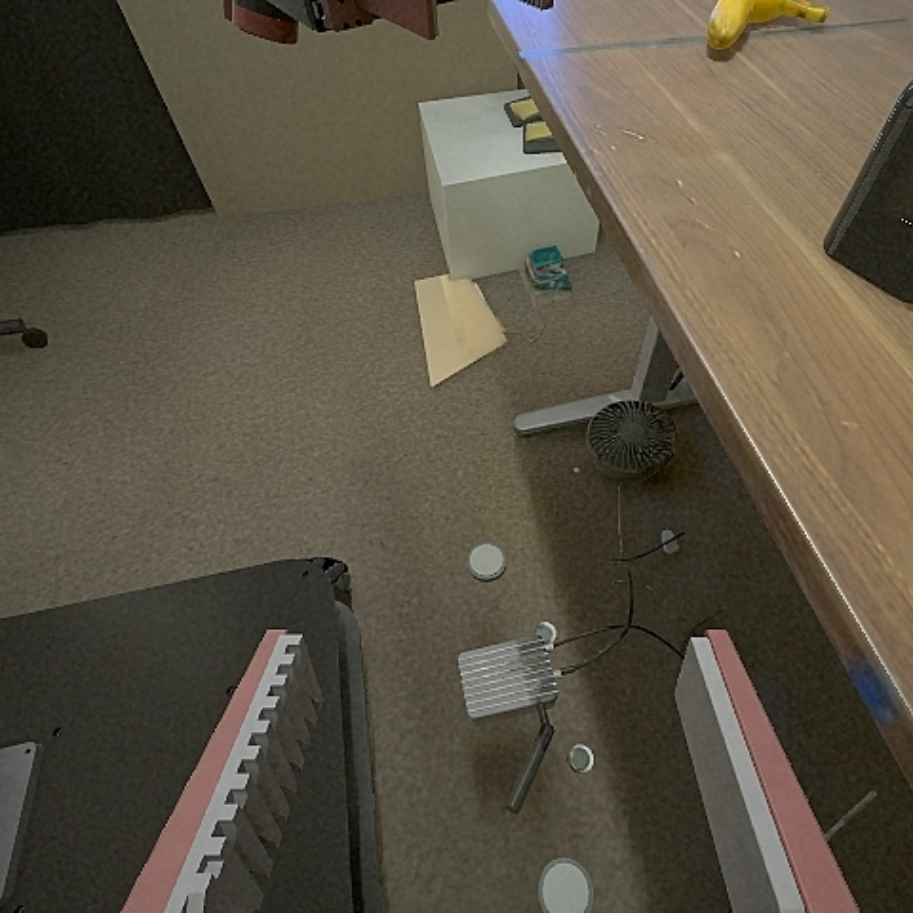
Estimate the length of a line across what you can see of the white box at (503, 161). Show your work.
Real size ≈ 56.0 cm
Endpoints: (488, 93), (525, 258)
Size in pixels = sqrt((525 - 488)^2 + (258 - 93)^2) = 169 px
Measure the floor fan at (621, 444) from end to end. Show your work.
Real size ≈ 21.3 cm
Endpoints: (593, 458), (671, 420)
Size in pixels = sqrt((671 - 593)^2 + (458 - 420)^2) = 87 px
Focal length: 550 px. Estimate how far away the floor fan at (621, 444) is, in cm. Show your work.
Distance = focal length * real size / size in pixels = 550 * 21.3 / 87 = 134.7 cm
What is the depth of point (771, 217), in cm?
39.9
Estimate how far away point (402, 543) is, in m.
1.208
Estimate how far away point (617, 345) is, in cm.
156.4
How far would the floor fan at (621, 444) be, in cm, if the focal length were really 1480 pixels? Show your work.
Distance = focal length * real size / size in pixels = 1480 * 21.3 / 87 = 362.3 cm
